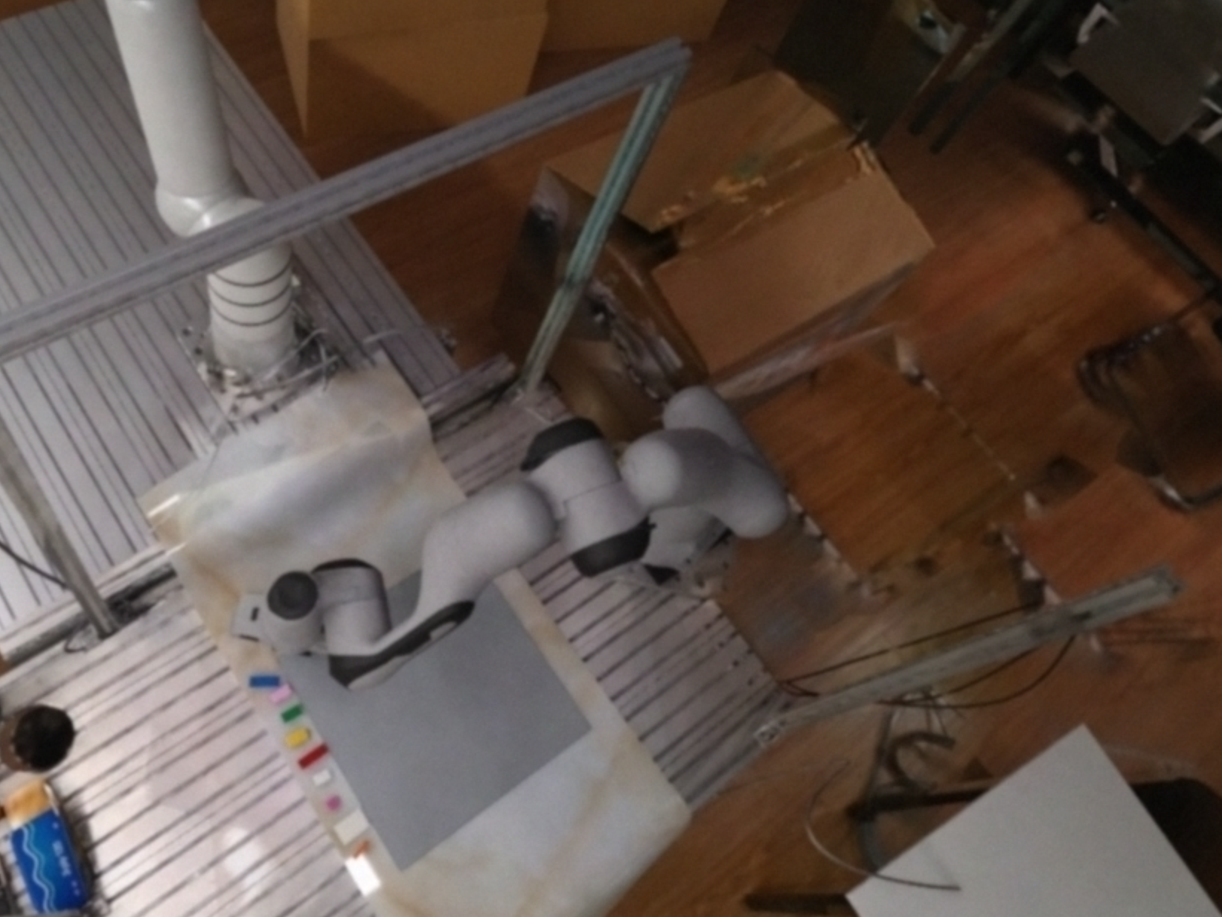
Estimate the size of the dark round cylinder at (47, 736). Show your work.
Actual size ≈ 9.3 cm
Edges: (10, 736), (74, 736)
Size in pixels = 74 − 10 = 64 px
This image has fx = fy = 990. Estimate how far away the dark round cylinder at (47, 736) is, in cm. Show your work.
Distance = focal length × actual size ÷ size in pixels = 990 × 9.3 ÷ 64 = 143.9 cm
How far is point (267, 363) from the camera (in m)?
1.729
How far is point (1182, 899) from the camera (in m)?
1.750
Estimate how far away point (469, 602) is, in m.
1.323
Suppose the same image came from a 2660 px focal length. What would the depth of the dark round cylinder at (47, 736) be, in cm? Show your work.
Distance = focal length × actual size ÷ size in pixels = 2660 × 9.3 ÷ 64 = 386.5 cm
